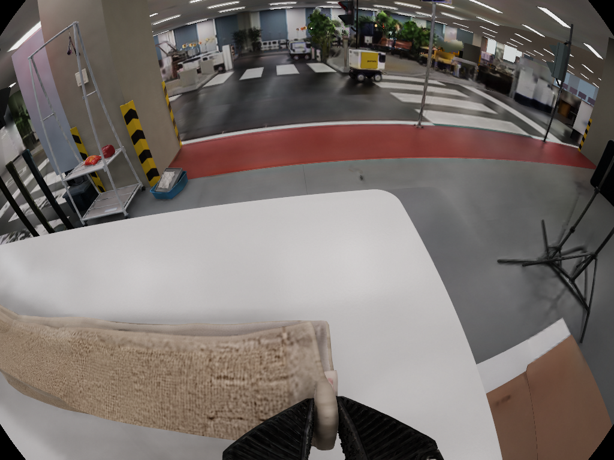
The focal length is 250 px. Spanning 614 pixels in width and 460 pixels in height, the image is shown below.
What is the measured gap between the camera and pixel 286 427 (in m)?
0.077

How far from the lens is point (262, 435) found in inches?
2.69

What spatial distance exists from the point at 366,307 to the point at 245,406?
18.5 cm

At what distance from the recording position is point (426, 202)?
5.293 feet

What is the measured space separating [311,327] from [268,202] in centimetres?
29.1

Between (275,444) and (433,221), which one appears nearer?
(275,444)

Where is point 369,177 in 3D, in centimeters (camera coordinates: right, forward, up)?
(47.7, 183.8, 39.9)

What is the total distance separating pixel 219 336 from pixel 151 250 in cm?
26.8

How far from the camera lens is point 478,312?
39.45 inches

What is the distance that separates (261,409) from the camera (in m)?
0.108

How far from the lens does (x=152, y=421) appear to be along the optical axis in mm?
103

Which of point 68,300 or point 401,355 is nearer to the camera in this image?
point 401,355

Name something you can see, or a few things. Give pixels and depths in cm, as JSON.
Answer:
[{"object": "blue bin", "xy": [170, 193], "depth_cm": 173.7}, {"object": "rack", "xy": [104, 165], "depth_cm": 133.6}, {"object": "tan towel", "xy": [216, 389], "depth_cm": 11.8}]

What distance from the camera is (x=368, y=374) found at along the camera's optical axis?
21.3cm

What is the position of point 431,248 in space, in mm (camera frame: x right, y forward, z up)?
(716, 1317, -109)

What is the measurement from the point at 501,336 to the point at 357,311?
117.8 centimetres

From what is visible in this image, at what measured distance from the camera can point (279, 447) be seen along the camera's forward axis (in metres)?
0.062

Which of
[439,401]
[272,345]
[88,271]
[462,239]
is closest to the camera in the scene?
[272,345]
